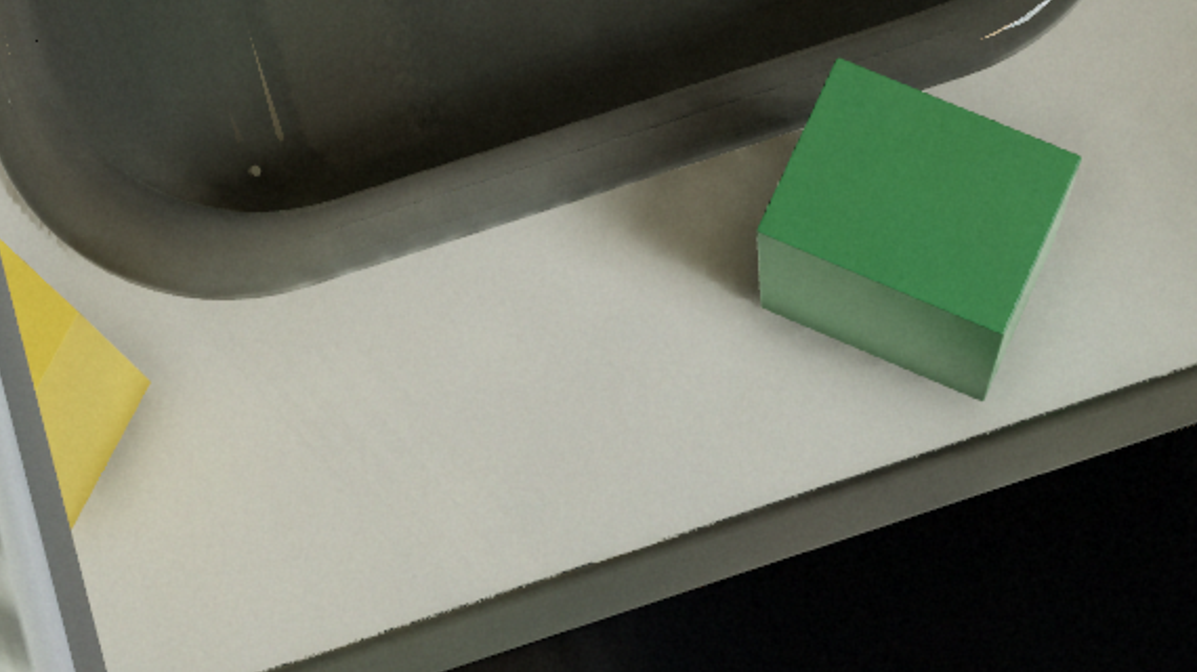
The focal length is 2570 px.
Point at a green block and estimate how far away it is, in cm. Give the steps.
Location: (912, 250)
Opposite edges: (783, 173), (1036, 281)
Size in the image = sqrt((1036 - 783)^2 + (281 - 173)^2) = 275 px
True size: about 3.6 cm
Depth = focal length * true size / size in the image = 2570 * 3.6 / 275 = 33.6 cm
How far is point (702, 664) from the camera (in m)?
0.359
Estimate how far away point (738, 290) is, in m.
0.377
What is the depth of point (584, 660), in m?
0.361
